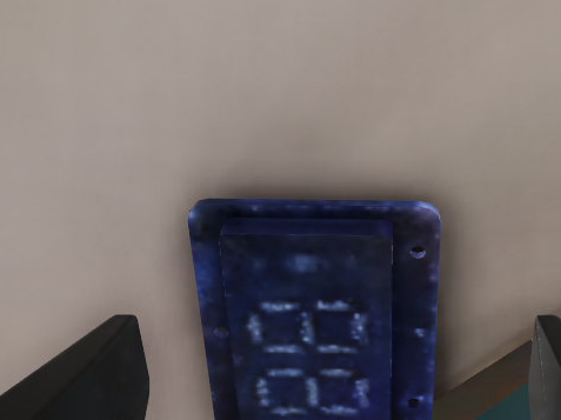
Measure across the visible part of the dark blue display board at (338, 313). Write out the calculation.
True size: about 3.3 cm
Opposite edges: (199, 313), (437, 313)
Apparent size = 437 - 199 = 238 px
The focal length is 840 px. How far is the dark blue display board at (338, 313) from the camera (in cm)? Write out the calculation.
Depth = focal length * true size / apparent size = 840 * 3.3 / 238 = 11.6 cm
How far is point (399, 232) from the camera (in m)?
0.11
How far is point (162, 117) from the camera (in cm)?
10.9
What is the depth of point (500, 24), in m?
0.10
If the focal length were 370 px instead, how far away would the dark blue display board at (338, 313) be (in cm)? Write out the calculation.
Depth = focal length * true size / apparent size = 370 * 3.3 / 238 = 5.1 cm
